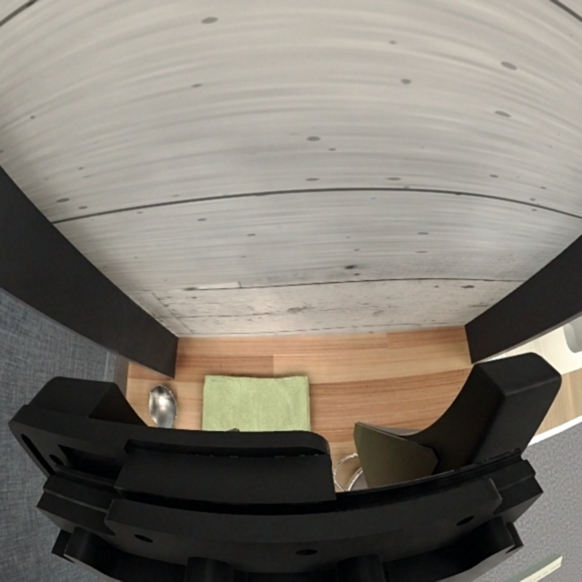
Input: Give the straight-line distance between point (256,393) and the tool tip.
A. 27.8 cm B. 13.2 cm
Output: B
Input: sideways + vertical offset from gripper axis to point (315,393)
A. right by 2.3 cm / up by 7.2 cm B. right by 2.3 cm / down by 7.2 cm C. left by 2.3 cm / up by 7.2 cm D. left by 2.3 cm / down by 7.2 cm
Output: B
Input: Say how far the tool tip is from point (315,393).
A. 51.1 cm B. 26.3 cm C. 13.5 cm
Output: C
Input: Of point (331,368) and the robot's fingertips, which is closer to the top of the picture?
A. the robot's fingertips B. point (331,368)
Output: B
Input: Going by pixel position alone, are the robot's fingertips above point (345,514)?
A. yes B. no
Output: A
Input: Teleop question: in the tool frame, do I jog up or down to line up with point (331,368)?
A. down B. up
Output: A
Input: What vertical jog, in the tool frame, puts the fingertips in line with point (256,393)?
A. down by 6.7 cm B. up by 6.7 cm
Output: A
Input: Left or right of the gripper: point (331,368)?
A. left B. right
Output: B
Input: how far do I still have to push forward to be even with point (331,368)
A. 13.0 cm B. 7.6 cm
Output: A
